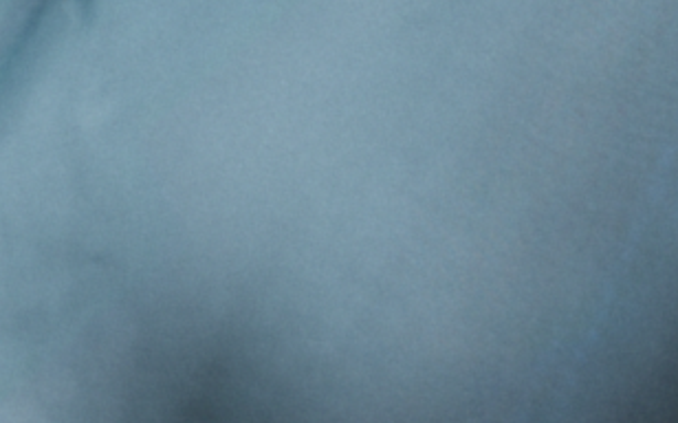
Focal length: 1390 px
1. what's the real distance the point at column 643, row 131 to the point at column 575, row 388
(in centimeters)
around 5.7 cm
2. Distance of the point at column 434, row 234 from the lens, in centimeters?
around 29.8 cm
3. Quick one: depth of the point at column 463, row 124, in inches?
around 11.9 in
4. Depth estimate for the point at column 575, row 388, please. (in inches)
around 11.8 in
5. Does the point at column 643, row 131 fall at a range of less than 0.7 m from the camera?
yes
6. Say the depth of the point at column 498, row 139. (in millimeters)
around 303 mm
